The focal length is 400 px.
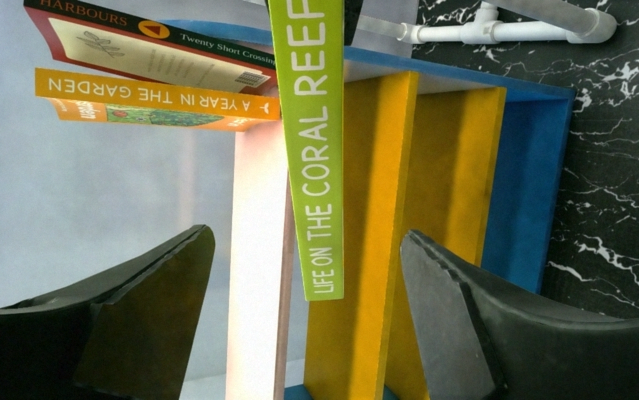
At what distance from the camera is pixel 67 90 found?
0.31 m

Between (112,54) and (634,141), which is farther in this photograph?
(634,141)

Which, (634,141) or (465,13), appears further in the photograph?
(465,13)

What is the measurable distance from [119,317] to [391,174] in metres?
0.38

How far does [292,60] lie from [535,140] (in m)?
0.55

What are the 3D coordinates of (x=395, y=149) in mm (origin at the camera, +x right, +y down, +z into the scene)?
(84, -55, 437)

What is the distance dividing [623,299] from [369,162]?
13.76 inches

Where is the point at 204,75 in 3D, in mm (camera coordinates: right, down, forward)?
(-113, -122, 391)

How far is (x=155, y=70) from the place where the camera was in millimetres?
395

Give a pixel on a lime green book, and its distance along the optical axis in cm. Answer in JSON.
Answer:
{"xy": [318, 27], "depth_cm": 12.4}

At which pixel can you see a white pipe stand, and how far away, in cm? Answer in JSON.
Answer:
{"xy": [481, 30], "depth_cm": 63.3}

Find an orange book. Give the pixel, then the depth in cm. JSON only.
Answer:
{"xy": [250, 111], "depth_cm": 37.7}

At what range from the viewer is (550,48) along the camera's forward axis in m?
0.57

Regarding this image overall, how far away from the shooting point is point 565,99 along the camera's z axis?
53.4 centimetres

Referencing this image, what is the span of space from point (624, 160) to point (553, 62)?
0.17 m

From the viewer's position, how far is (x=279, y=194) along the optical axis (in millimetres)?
393

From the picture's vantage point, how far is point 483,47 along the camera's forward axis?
2.205 feet

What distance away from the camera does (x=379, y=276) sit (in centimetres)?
46.5

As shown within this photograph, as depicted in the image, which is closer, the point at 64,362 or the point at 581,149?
the point at 64,362

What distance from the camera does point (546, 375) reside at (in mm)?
66
